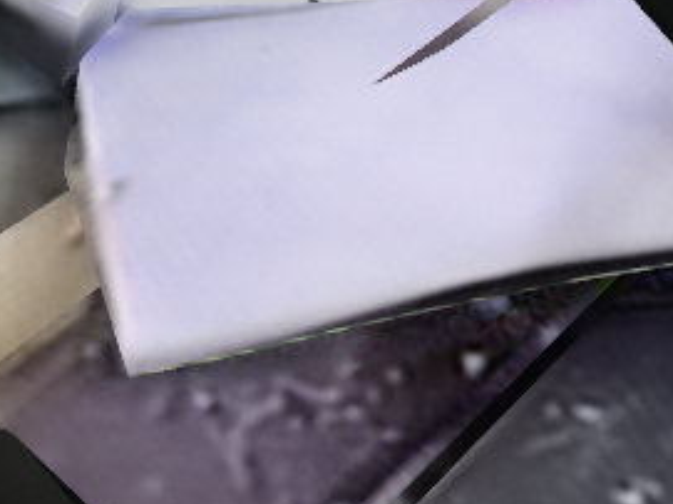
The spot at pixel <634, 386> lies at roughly 24.1 centimetres from the camera.
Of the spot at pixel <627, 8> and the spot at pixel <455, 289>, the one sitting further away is the spot at pixel <627, 8>.
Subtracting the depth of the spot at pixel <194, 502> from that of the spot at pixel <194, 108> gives 4.9 centimetres.
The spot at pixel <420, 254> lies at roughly 24.5 centimetres from the camera.
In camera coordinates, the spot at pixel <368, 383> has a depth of 26.5 centimetres.
